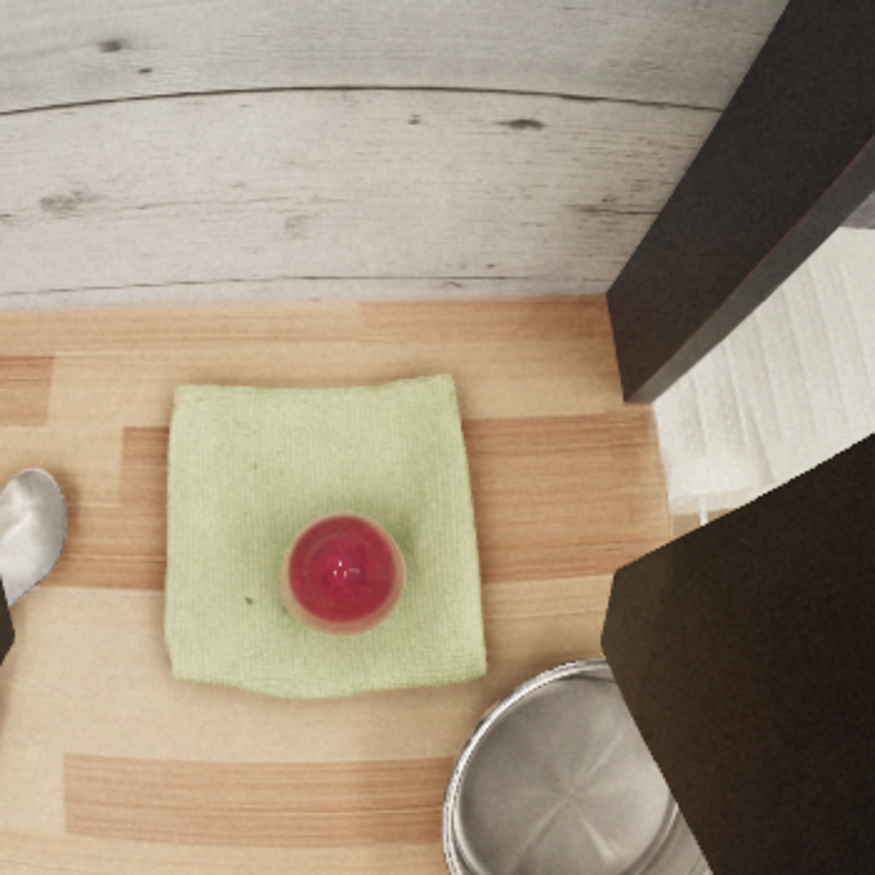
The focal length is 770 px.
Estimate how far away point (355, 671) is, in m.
0.238
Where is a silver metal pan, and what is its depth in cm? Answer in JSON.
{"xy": [569, 786], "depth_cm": 22.8}
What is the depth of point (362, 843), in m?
0.222
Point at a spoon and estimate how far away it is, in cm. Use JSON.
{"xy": [41, 517], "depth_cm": 26.2}
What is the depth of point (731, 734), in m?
0.054
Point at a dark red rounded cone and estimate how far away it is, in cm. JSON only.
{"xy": [365, 574], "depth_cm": 21.3}
